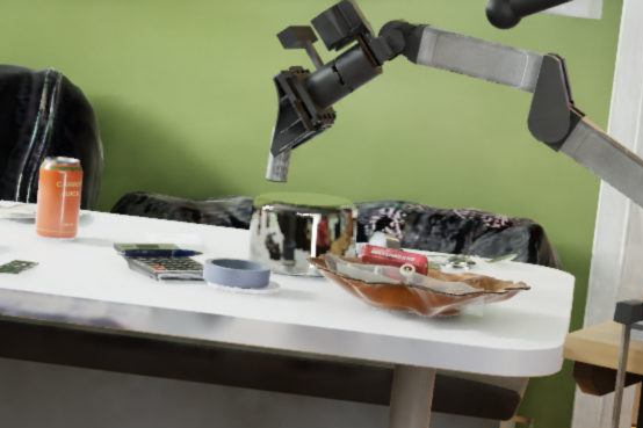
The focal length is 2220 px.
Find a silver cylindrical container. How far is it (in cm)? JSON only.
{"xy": [281, 162], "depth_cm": 332.3}
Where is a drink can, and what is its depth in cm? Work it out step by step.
Position in the image: (53, 193)
Endpoints: (55, 240), (62, 156)
Size in pixels = √((62 − 55)² + (240 − 156)²) = 84 px
Real size ≈ 13.5 cm
Distance = focal length × real size / size in pixels = 2220 × 13.5 / 84 = 356.8 cm
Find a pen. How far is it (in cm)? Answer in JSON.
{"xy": [182, 254], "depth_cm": 326.1}
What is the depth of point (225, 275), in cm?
312.4
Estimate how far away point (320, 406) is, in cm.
381.0
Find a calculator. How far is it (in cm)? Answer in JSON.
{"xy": [154, 268], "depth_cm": 316.9}
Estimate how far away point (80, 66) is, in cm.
431.6
